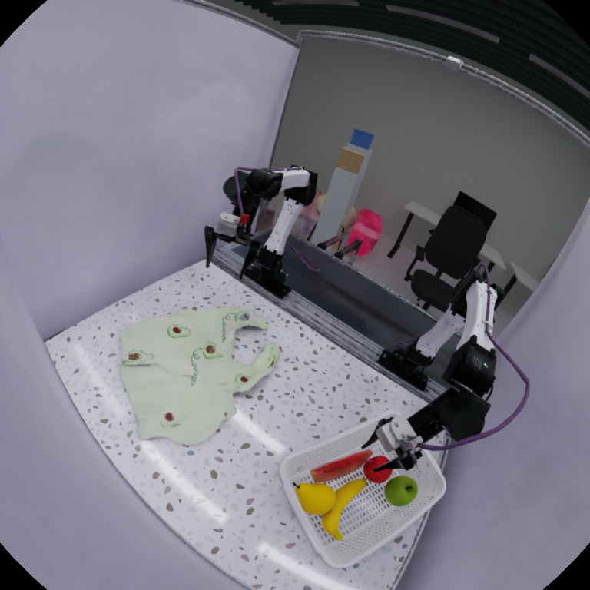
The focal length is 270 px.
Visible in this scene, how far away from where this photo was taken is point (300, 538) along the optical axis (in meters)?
0.388

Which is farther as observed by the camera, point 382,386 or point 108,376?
point 382,386

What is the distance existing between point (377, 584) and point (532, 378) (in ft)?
2.056

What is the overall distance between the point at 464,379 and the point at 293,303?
68.0 cm

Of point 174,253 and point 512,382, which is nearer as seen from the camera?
point 512,382

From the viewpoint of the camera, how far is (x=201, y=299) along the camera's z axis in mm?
860

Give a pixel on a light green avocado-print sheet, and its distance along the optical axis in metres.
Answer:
(165, 359), 0.624 metres

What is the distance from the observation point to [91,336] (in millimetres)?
617

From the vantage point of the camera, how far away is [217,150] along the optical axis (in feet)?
2.652

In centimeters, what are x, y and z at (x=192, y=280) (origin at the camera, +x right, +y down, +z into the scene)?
(-37.6, -5.5, 92.4)

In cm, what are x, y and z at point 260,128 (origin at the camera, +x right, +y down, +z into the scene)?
(-13.6, -66.0, 90.6)

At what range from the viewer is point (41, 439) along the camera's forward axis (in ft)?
0.465

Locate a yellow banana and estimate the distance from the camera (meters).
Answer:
(345,491), 0.456 meters

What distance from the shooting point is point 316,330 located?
0.921 metres

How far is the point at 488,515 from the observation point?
1.002 ft

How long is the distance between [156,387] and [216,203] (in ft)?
2.322

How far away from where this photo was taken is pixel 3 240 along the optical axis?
0.349 metres

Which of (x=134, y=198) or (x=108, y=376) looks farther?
(x=134, y=198)

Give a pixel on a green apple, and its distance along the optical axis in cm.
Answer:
[402, 492], 43.6 cm

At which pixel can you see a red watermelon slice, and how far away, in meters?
(353, 464), 0.497 meters

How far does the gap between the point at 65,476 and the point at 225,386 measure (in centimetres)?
49.8

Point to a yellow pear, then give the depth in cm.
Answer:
[319,502], 40.1 cm

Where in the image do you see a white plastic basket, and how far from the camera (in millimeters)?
(323, 551), 305 millimeters
